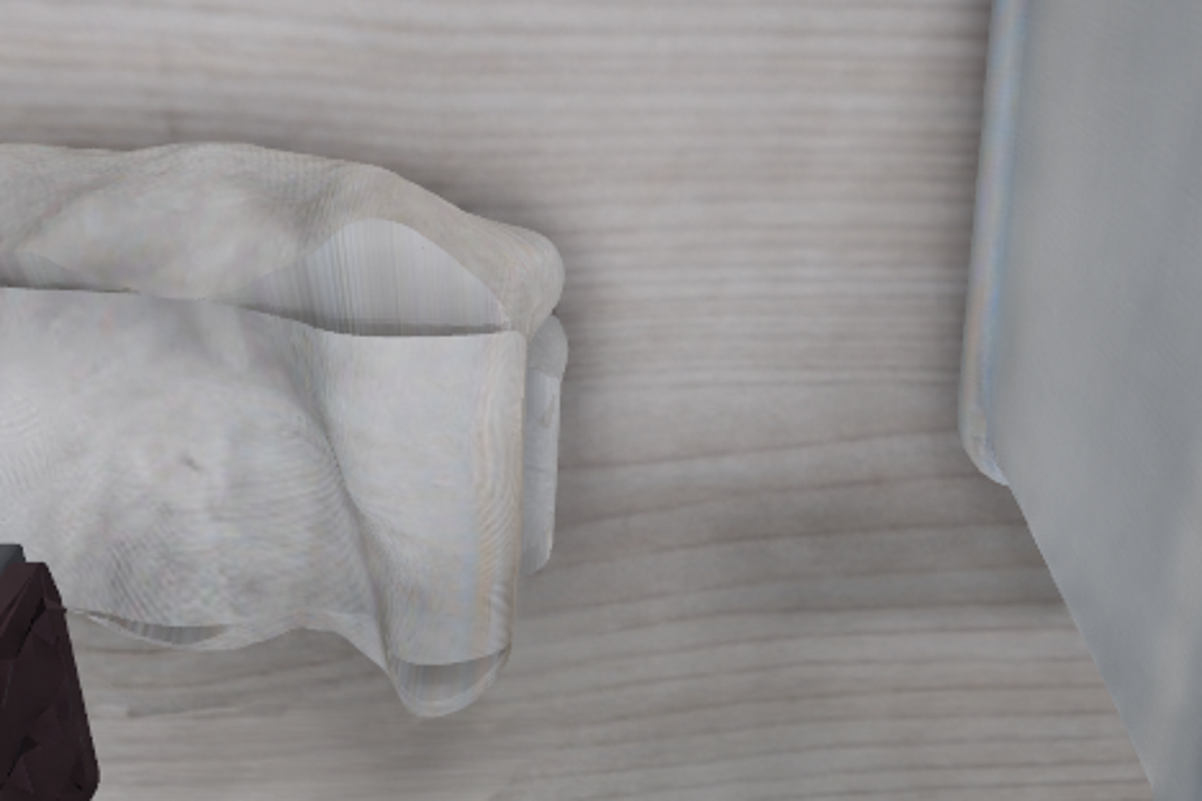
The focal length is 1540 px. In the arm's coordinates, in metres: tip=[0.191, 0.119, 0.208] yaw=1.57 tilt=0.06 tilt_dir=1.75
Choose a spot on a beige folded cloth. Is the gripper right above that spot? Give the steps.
Beige folded cloth: at (312, 450)
Going straight down, the gripper lands at: (638, 212)
Error right in the picture ≈ -0.041 m
Error up in the picture ≈ -0.018 m
Picture right, in the arm's axes = (cos(yaw), sin(yaw)) = (cos(1.57), sin(1.57)) = (0.001, 1.000)
Picture up, in the arm's axes = (-sin(yaw), cos(yaw)) = (-1.000, 0.001)
Move = error right × picture right + error up × picture up = -0.041 × (0.001, 1.000) + (-0.018) × (-1.000, 0.001) = (0.018, -0.041) m
Target = tip + move = (0.191, 0.119) + (0.018, -0.041) = (0.209, 0.078) m
Length of the move = √(0.018² + (-0.041)²) = 0.045 m
Lined up (within 0.02 m)? 0.045 ≥ 0.02, so no
